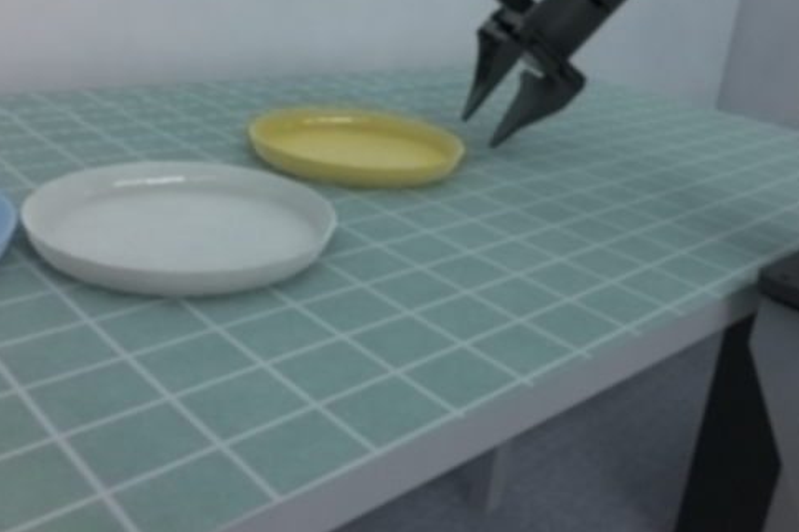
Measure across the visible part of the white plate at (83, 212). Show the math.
Actual span: about 18.0 cm
Opposite edges: (24, 228), (333, 228)
Apparent span = 333 - 24 = 309 px
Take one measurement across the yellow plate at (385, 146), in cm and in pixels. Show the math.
Actual span: about 18.0 cm
Opposite edges: (250, 138), (460, 157)
Apparent span = sqrt((460 - 250)^2 + (157 - 138)^2) = 211 px
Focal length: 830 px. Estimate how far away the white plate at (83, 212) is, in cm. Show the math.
Distance = focal length * actual span / apparent span = 830 * 18.0 / 309 = 48.3 cm
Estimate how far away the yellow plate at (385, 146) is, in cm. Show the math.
Distance = focal length * actual span / apparent span = 830 * 18.0 / 211 = 70.8 cm
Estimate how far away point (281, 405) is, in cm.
35.0
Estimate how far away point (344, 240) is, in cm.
53.1
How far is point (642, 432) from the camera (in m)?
1.669
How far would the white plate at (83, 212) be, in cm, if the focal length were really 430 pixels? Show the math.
Distance = focal length * actual span / apparent span = 430 * 18.0 / 309 = 25.0 cm
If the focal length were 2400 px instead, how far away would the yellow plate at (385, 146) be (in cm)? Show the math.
Distance = focal length * actual span / apparent span = 2400 * 18.0 / 211 = 204.7 cm
